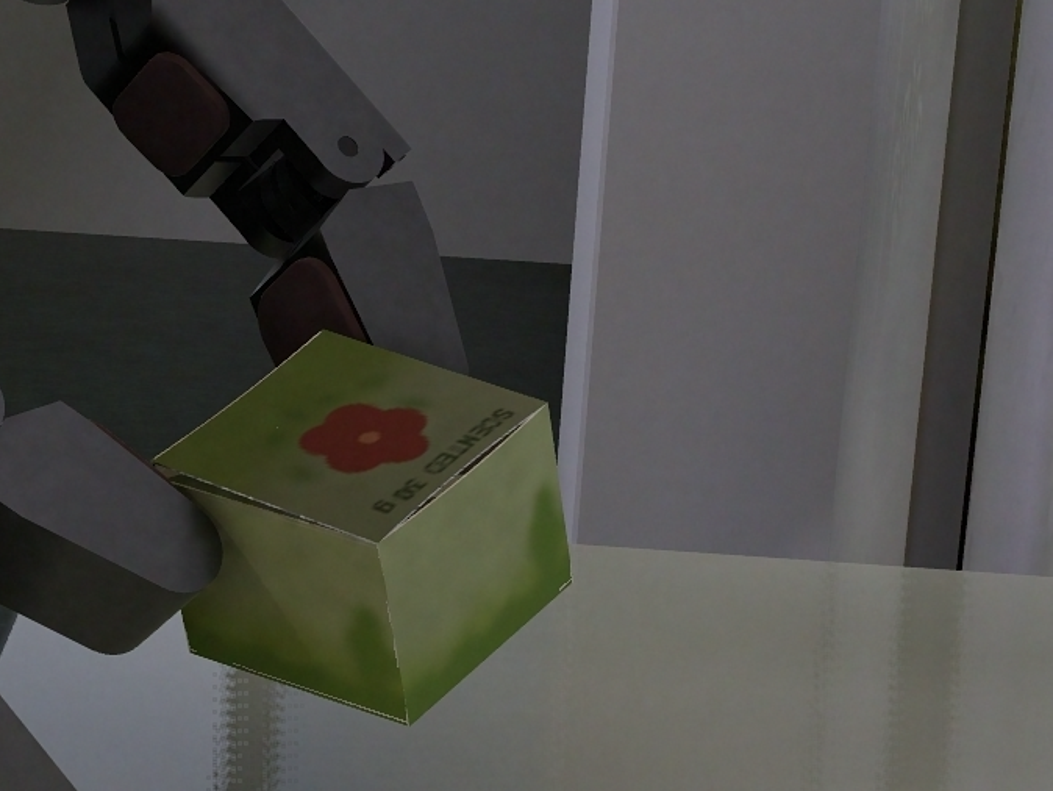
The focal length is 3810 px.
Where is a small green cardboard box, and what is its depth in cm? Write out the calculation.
Location: (321, 469)
Edge pixels: (153, 458), (562, 591)
Size in the image = sqrt((562 - 153)^2 + (591 - 458)^2) = 430 px
Actual size ≈ 8.9 cm
Depth = focal length * actual size / size in the image = 3810 * 8.9 / 430 = 78.9 cm
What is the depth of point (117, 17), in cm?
81.6
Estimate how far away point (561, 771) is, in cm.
89.1
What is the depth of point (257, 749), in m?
0.90
